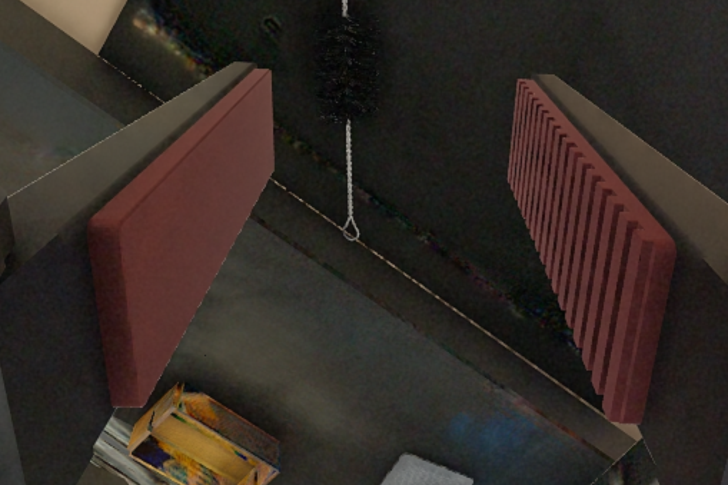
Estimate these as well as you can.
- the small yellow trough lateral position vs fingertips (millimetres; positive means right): -86
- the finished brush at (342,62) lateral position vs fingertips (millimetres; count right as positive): -21
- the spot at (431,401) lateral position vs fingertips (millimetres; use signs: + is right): 14
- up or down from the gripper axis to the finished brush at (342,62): down
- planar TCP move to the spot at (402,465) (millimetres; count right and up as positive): (2, -181)
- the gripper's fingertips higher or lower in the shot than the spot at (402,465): higher
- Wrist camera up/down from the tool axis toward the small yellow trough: down
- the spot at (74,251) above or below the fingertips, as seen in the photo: below
